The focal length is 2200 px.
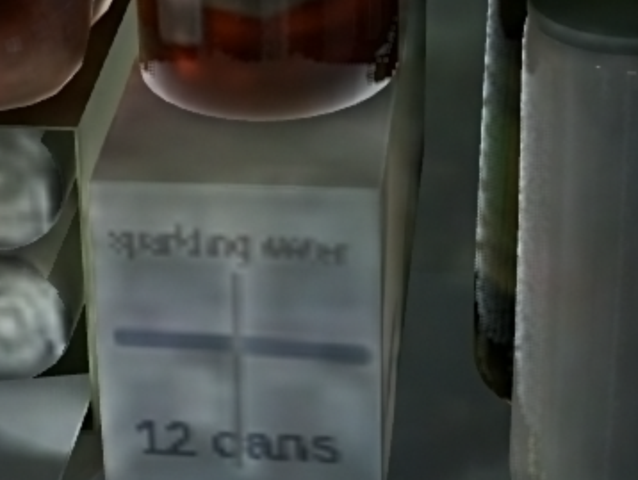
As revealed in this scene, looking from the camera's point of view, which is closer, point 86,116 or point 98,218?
point 98,218

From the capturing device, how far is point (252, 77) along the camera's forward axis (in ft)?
2.065

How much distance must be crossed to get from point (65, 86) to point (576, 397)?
0.179 metres

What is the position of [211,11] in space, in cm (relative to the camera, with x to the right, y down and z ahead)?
(-3.1, -6.5, 62.2)

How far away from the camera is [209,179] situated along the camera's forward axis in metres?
0.607

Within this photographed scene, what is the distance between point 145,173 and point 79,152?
0.041m

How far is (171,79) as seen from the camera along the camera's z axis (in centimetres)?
64.2

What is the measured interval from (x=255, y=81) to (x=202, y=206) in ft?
0.147

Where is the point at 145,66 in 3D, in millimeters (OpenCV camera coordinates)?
(-52, -52, 655)

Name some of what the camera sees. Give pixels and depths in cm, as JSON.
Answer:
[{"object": "white carton", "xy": [209, 220], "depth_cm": 60.9}]

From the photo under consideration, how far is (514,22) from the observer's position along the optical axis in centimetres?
64.0

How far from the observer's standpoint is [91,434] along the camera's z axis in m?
0.694

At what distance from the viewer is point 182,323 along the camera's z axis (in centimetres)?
62.7

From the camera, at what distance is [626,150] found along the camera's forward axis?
1.903ft

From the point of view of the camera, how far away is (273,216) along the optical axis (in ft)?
1.992

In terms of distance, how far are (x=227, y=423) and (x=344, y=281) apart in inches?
2.40
